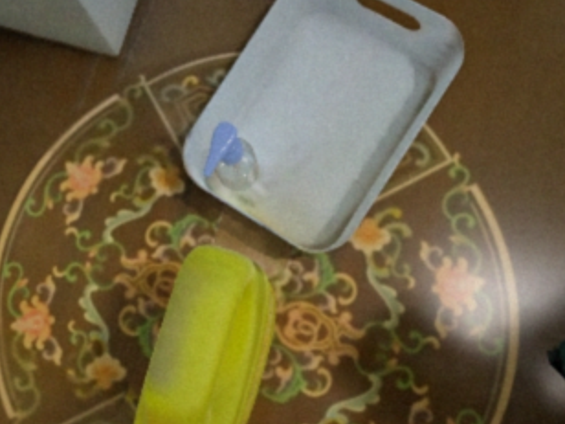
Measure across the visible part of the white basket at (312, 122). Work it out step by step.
Real size ≈ 14.8 cm
Edge pixels: (243, 51), (403, 154)
Apparent size = sqrt((403 - 243)^2 + (154 - 51)^2) = 190 px
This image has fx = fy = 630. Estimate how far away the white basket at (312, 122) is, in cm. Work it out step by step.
Depth = focal length * real size / apparent size = 630 * 14.8 / 190 = 49.1 cm
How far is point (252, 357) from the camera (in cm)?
34.9
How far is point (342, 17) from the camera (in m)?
0.541
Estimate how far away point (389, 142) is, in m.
0.524
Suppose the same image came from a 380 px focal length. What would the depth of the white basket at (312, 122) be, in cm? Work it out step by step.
Depth = focal length * real size / apparent size = 380 * 14.8 / 190 = 29.6 cm
